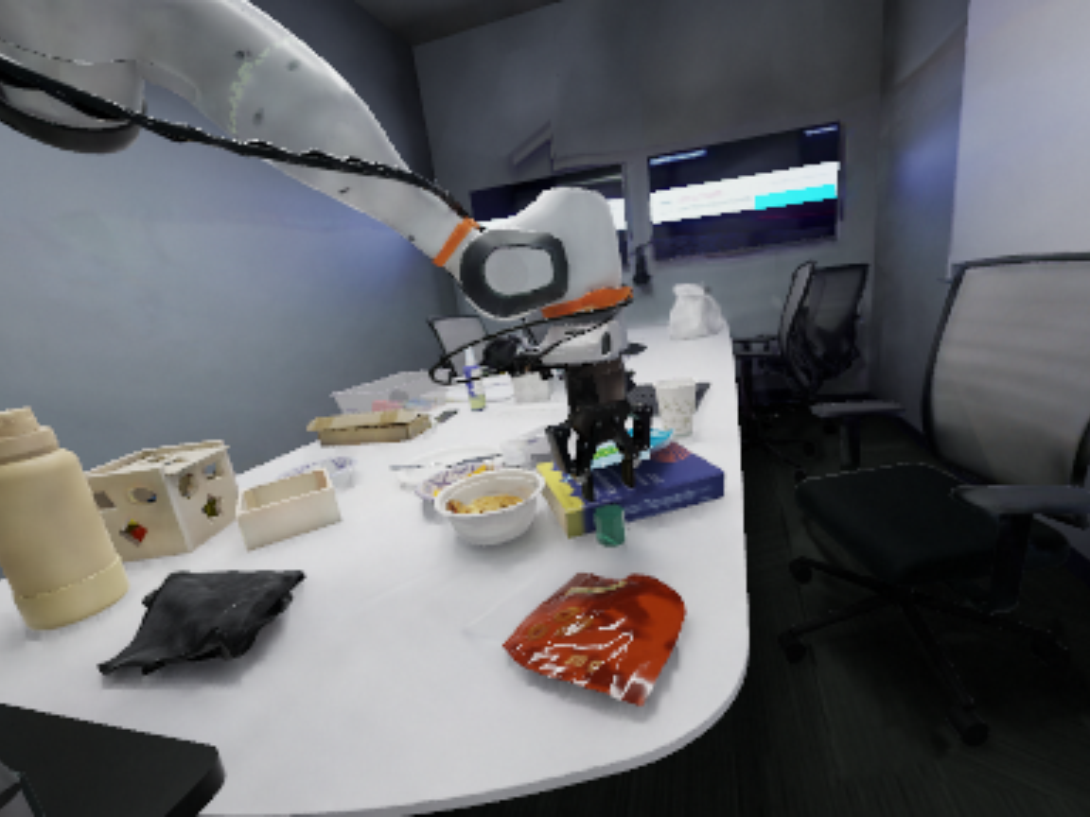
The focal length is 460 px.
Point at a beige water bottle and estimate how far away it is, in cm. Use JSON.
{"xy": [55, 582], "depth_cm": 54.8}
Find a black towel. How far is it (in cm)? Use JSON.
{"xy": [185, 617], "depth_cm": 48.8}
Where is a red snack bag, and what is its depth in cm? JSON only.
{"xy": [583, 614], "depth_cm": 42.4}
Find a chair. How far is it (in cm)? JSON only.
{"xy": [997, 350], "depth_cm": 118.0}
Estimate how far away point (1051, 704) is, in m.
1.10
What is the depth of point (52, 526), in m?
0.54
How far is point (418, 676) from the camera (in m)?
0.42
